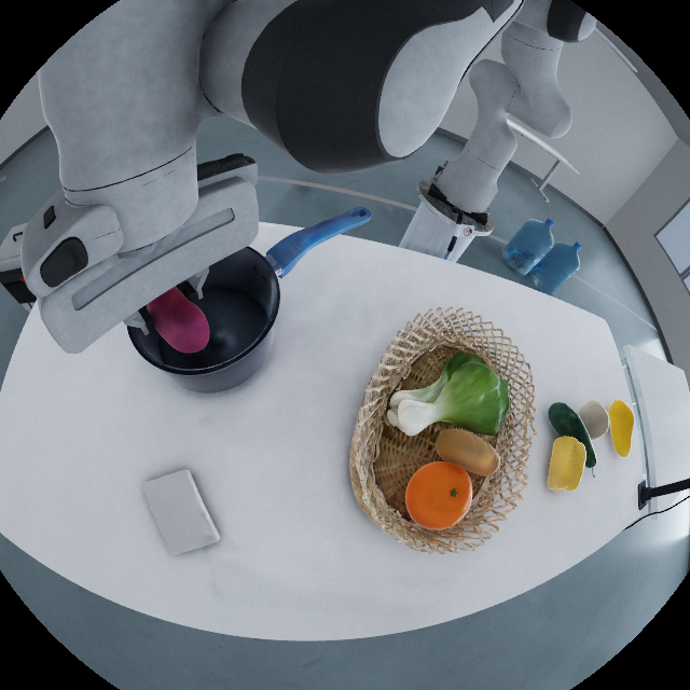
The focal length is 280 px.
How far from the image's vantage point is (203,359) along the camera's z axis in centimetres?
31.8

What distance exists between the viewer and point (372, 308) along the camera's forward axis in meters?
0.41

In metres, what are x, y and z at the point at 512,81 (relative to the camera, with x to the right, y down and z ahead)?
(0.343, -0.540, 0.326)

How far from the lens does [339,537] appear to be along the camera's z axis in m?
0.27

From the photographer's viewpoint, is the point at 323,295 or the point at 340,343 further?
the point at 323,295

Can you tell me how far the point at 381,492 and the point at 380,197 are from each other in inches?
78.76

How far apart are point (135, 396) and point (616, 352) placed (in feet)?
3.64

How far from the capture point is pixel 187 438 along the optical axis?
0.28 meters

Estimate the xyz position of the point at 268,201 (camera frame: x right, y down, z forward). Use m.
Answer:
(-0.477, -0.903, 1.581)

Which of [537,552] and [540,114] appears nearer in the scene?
[537,552]

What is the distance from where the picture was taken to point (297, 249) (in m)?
0.32

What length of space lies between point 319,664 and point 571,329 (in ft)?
4.69

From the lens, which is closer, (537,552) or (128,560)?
(128,560)

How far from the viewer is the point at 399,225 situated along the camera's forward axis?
1.74 metres

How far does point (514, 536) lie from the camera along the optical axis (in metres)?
0.30

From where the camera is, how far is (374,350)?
1.256ft

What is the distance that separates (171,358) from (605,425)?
0.73 meters
